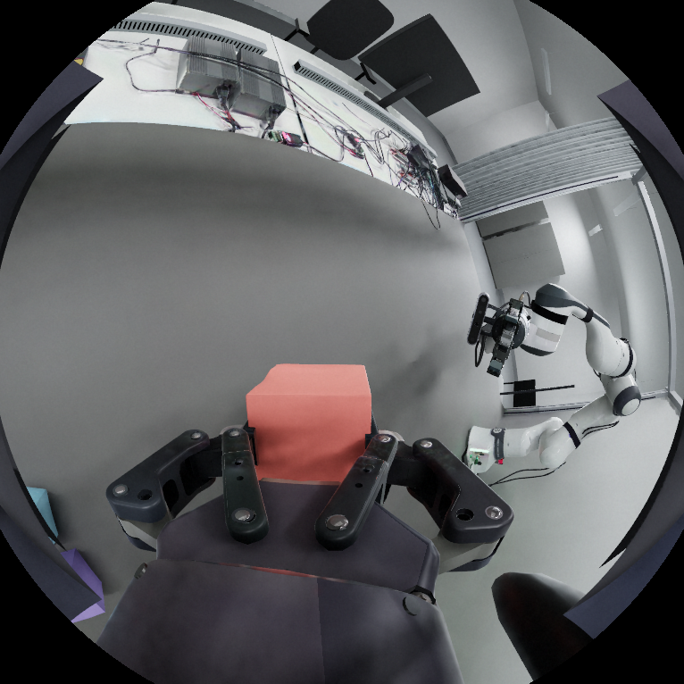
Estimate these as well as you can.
Q1. the camera and the spot at (x=436, y=216) less than 40 centimeters apart?
A1. no

Q2. What's the depth of the power supply at (x=205, y=81) in this frame? Answer in a sentence.
A2. I'd estimate 29.0 centimeters.

Q3. Between the dark box at (x=457, y=187) and the spot at (x=429, y=274), which is nearer the lens? Answer in a sentence.
A3. The spot at (x=429, y=274) is nearer the lens.

